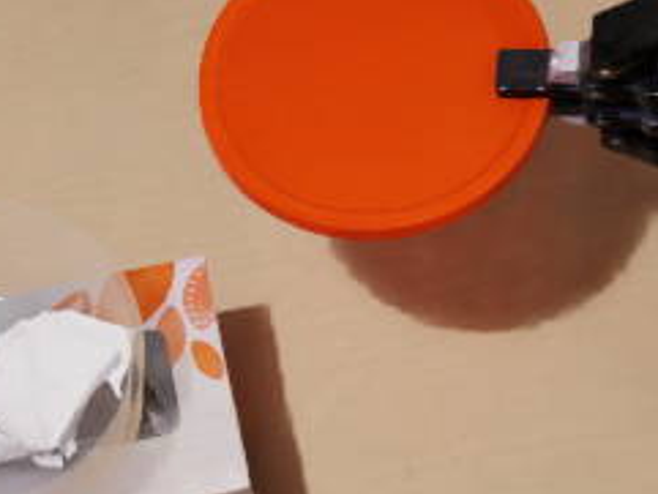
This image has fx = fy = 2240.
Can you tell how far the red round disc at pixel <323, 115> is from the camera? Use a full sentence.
Relative to the camera, the red round disc at pixel <323, 115> sits at a depth of 98.9 cm.
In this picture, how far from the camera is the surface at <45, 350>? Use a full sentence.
In camera coordinates, the surface at <45, 350> has a depth of 101.2 cm.
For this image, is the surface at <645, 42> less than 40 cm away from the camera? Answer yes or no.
no
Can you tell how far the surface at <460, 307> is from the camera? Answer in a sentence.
The distance from the camera to the surface at <460, 307> comes out to 119.1 cm.
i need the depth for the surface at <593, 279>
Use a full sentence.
The estimated depth of the surface at <593, 279> from the camera is 119.5 cm.
